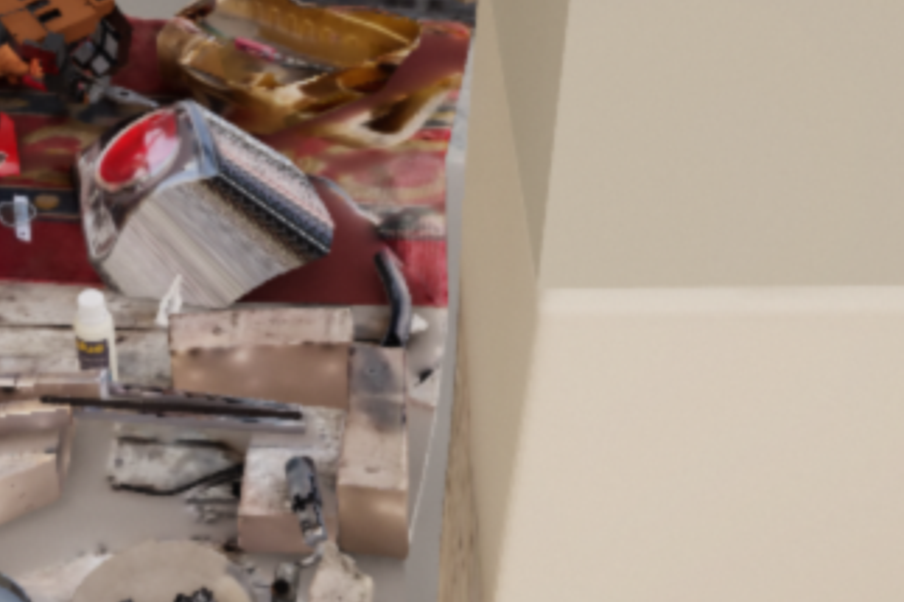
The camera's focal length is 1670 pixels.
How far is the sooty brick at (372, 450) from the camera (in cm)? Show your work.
Real span ≈ 24.2 cm
Opposite edges: (372, 347), (372, 554)
Span in the image = 554 - 347 = 207 px
Distance from the camera = focal length * real span / span in the image = 1670 * 24.2 / 207 = 195.2 cm
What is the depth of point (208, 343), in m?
1.96
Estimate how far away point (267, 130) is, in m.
2.44
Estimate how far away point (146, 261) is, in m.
2.15
